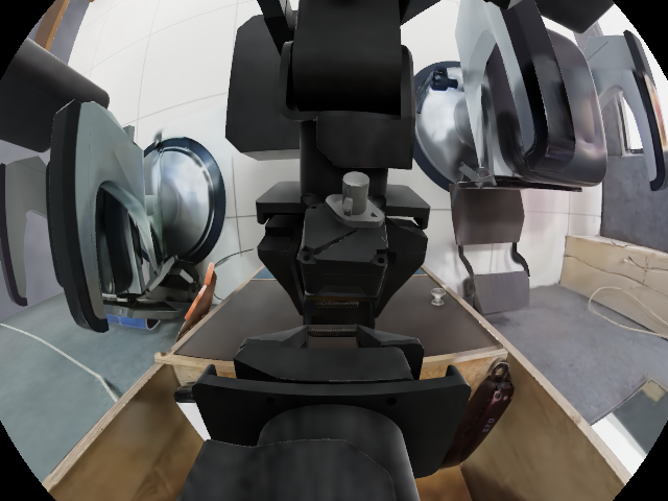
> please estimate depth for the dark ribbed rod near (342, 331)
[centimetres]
17.3
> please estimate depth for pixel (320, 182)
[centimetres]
14.0
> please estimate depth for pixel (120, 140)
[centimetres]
44.1
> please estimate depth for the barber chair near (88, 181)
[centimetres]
34.7
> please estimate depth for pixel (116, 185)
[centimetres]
45.6
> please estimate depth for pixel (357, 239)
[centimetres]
7.4
